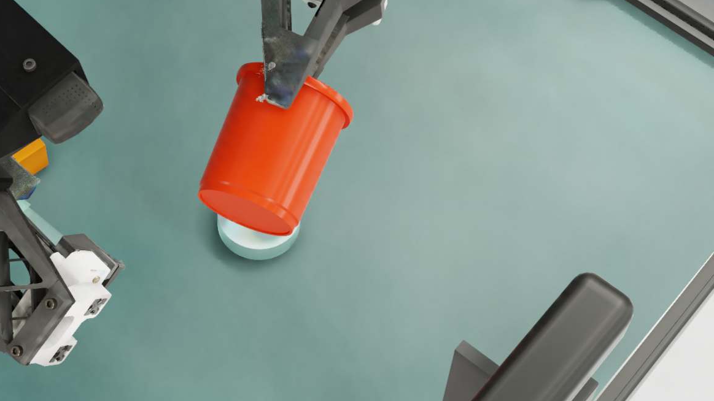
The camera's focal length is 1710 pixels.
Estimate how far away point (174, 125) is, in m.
1.113
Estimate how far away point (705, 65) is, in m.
1.150
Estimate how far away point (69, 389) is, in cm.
101.2
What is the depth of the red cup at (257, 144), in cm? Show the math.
Actual size ≈ 5.4 cm
Edges: (219, 132), (324, 167)
Apparent size = sqrt((324 - 219)^2 + (167 - 132)^2) = 111 px
Distance = focal length * actual size / apparent size = 1710 * 5.4 / 111 = 83.2 cm
